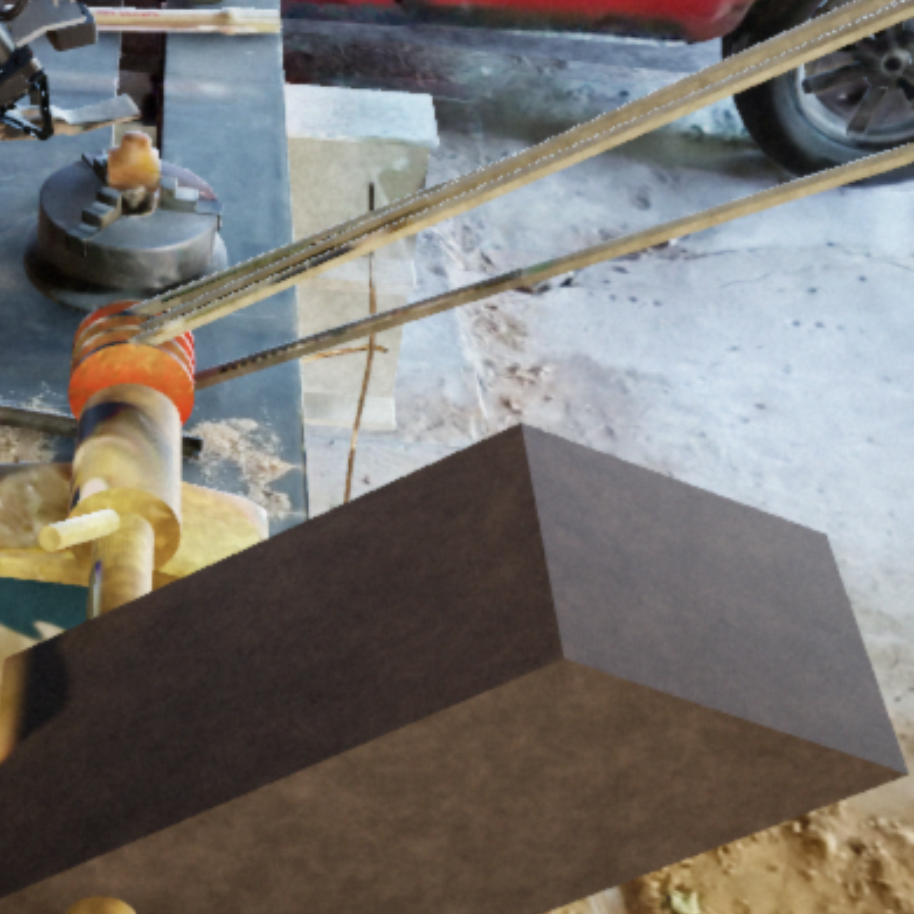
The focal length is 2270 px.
Who is nearer to the camera, the orange wooden block @ (122, 162) or the drive belts @ (223, 277)?
[a] the orange wooden block [b] the drive belts
Answer: [b]
How much is the width of the orange wooden block @ (122, 162)?
[a] 0.21 m [b] 0.10 m [c] 0.05 m [d] 0.02 m
Answer: [c]
